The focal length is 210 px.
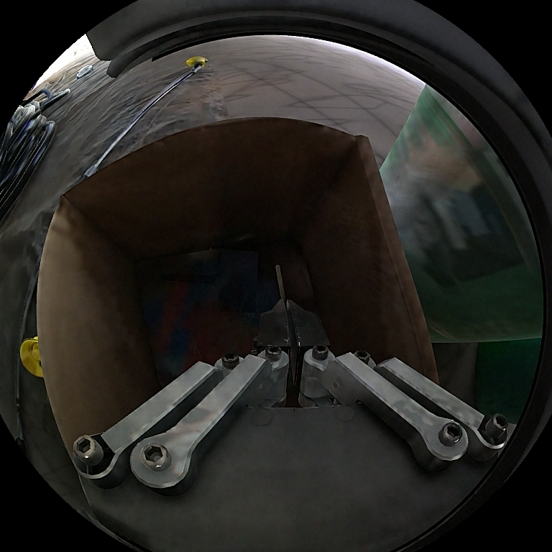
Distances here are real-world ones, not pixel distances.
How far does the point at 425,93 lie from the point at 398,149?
0.192 ft

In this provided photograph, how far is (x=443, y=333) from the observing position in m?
0.16

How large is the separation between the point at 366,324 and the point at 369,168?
99 millimetres

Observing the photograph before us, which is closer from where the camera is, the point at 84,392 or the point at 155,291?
the point at 84,392

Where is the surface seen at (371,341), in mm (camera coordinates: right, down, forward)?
(66, 45, 132)

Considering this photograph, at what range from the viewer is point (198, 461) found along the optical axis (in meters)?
0.03

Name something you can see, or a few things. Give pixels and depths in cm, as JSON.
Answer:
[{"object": "dark blue panel", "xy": [235, 296], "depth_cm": 20.8}]

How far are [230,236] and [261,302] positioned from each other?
0.241 ft

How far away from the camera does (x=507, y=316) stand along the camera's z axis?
80mm

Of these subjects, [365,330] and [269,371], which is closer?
[269,371]

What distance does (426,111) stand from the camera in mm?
89

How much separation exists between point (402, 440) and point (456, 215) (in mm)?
124

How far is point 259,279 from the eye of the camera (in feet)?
0.72

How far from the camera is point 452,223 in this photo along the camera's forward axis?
0.10 metres

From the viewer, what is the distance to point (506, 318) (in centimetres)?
8.1

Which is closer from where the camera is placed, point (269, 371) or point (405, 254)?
point (269, 371)

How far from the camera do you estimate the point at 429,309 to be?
5.94 inches

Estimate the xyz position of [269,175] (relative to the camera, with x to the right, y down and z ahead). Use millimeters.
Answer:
(-4, -66, 129)
